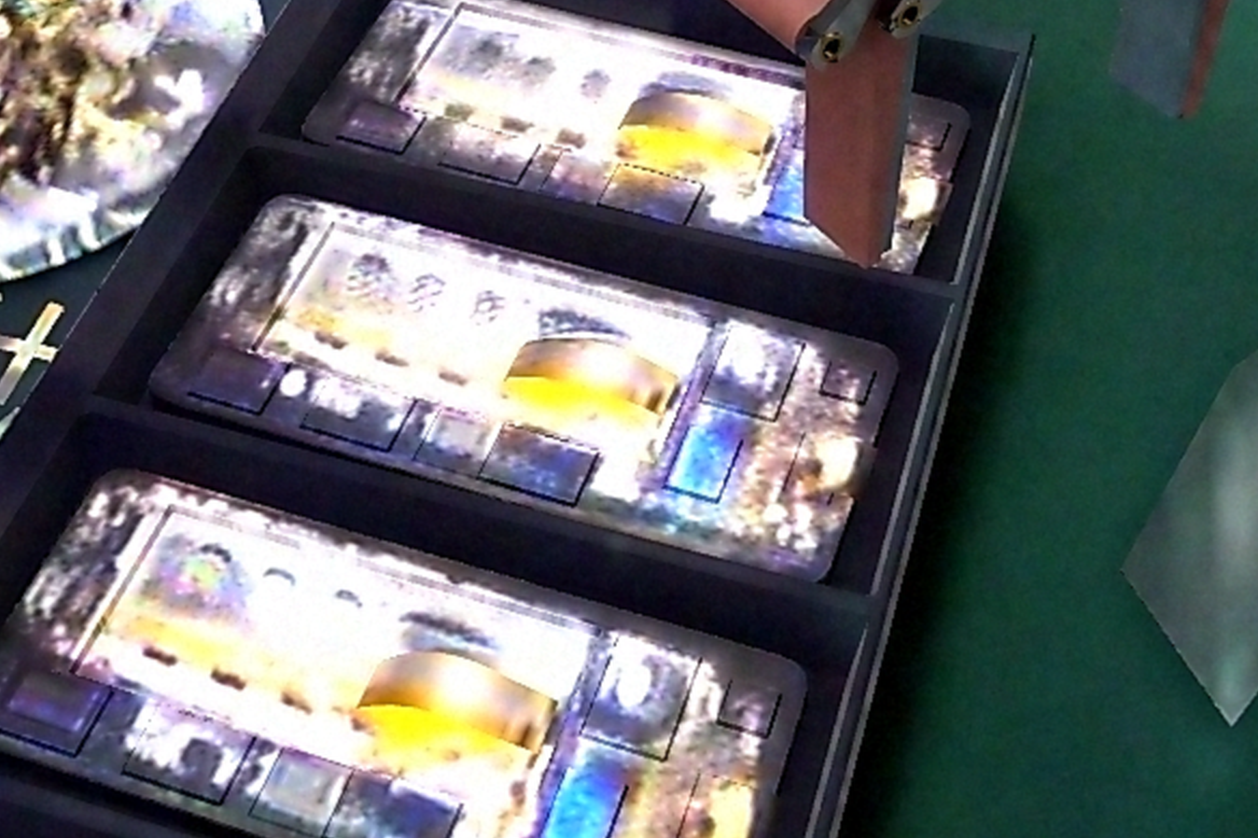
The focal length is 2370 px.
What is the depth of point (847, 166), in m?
0.47
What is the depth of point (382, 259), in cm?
57.0
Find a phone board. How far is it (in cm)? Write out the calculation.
Position in the image: (326, 703)
Opposite edges: (11, 612), (773, 832)
Apparent size = √((773 - 11)² + (832 - 612)²) = 793 px
Actual size ≈ 15.9 cm
Depth = focal length · actual size / apparent size = 2370 · 15.9 / 793 = 47.5 cm
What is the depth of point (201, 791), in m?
0.45
